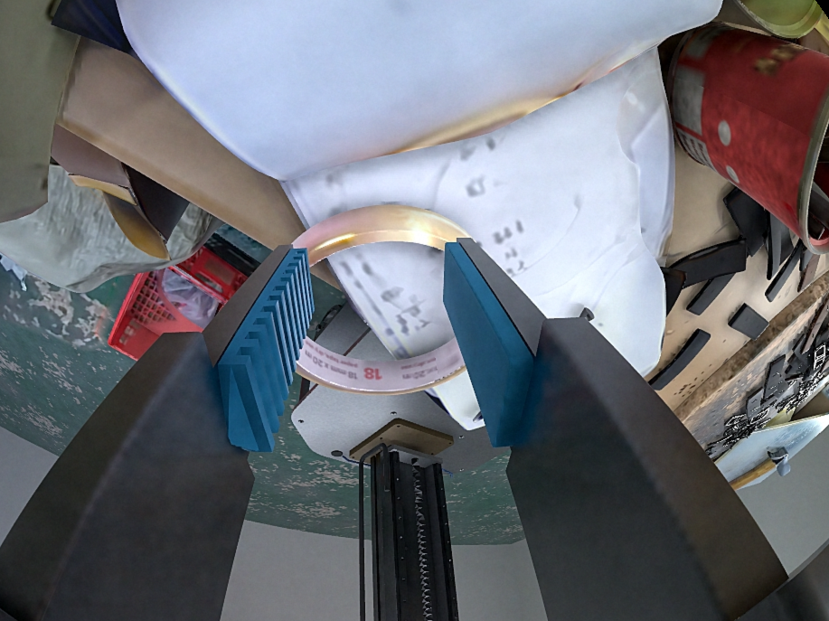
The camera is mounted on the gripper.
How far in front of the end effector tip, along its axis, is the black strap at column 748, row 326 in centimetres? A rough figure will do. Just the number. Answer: 7
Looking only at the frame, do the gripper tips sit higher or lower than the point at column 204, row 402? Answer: higher
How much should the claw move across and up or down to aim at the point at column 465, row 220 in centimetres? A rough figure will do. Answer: right by 3, up by 0
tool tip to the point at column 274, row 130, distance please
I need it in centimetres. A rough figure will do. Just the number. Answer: 4
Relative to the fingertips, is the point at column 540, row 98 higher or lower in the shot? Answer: higher
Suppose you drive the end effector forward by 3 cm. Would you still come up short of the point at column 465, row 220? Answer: yep
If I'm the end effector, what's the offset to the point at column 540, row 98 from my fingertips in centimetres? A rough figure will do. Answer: right by 4, up by 5, forward by 2
